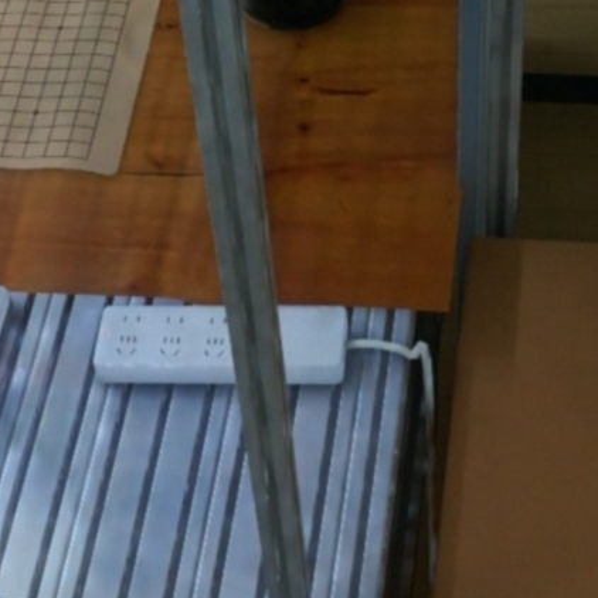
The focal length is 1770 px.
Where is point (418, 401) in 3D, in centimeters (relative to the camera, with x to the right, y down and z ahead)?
(15.9, 13.6, 236.0)

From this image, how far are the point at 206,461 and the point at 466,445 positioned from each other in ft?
0.830

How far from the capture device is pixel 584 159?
2.870 metres

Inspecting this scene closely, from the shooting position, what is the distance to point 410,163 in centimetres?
184.7

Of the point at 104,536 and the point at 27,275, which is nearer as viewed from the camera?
the point at 104,536

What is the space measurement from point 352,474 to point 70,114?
0.556 m

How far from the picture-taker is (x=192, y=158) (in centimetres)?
187.3

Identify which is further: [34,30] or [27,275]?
[34,30]

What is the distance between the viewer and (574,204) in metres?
2.809

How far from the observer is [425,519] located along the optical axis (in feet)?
8.038

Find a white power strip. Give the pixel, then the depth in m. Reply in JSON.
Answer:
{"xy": [153, 335], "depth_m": 1.684}

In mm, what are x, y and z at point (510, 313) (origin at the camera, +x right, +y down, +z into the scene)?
(212, 15, 1787)

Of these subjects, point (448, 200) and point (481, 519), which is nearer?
point (481, 519)

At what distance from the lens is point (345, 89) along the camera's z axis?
6.312 feet

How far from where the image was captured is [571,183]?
2.838 m

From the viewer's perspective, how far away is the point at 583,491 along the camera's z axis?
164.6cm

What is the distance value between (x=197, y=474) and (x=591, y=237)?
1.285m

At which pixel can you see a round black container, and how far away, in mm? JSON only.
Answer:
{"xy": [329, 14], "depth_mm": 1990}

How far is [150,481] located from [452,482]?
0.282m
